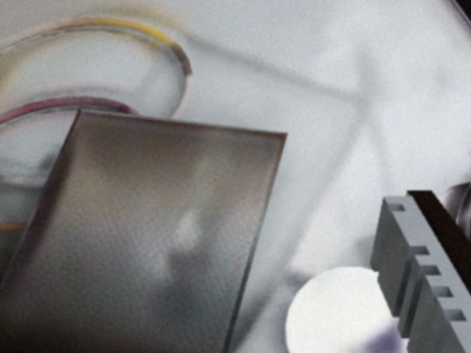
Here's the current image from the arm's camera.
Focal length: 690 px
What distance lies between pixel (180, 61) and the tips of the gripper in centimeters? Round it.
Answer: 4
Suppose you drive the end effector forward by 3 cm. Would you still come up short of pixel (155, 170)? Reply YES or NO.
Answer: NO
